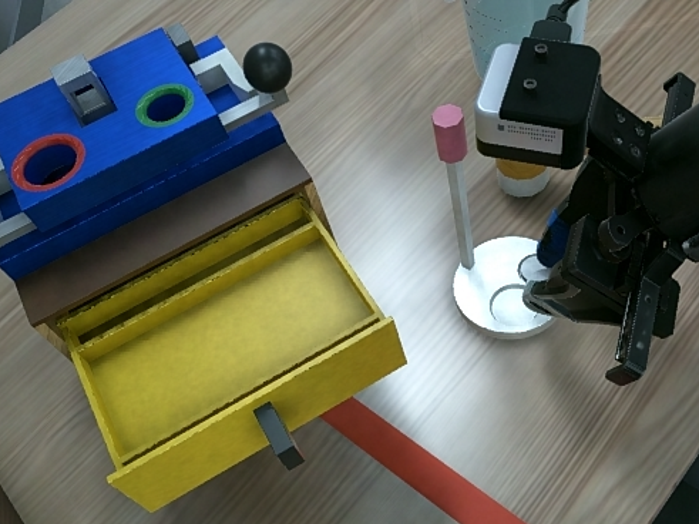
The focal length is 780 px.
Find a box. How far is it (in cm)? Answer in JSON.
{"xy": [258, 333], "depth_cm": 35.8}
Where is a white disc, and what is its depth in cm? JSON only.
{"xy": [480, 269], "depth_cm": 45.3}
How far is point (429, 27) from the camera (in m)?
0.575
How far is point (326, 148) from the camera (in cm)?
52.7
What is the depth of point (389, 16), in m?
0.587
